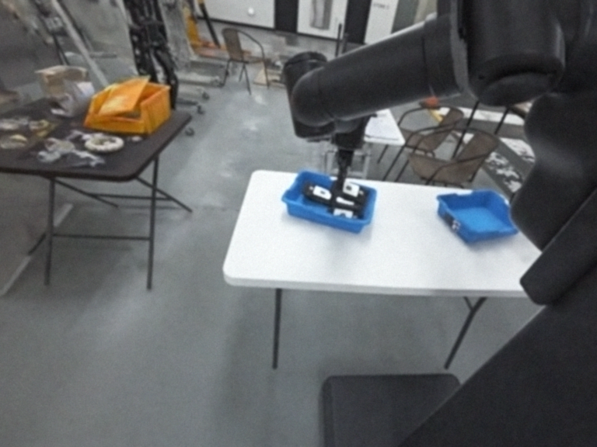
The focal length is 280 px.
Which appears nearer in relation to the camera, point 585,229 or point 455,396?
point 585,229

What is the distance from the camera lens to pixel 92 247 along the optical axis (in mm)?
1927

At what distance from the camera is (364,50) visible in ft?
1.139

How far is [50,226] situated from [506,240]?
2.192 m

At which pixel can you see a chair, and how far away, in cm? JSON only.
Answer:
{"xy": [422, 168], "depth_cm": 212.1}

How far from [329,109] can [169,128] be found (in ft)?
4.567

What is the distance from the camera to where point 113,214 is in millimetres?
2170

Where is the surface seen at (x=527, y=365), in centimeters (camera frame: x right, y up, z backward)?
(35.2, -21.6, -38.8)

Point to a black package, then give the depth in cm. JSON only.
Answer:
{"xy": [360, 193], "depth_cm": 93.4}

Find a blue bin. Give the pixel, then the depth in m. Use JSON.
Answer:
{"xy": [483, 208], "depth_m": 1.157}

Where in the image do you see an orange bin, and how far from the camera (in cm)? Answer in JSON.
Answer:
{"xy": [124, 109], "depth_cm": 135.8}

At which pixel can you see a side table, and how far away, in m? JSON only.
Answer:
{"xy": [130, 165], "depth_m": 1.251}

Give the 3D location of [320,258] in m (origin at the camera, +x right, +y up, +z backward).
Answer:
(0.080, -0.107, -0.887)

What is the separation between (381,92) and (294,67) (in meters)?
0.178

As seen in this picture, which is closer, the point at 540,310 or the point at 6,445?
the point at 540,310

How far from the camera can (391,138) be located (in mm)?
1802

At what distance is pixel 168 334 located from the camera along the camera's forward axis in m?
1.499

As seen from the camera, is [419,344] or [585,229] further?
[419,344]

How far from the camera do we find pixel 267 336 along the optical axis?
1.498 meters

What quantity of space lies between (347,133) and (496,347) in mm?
1560

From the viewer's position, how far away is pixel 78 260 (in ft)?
6.047

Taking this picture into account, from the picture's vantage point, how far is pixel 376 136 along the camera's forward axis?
5.921 feet
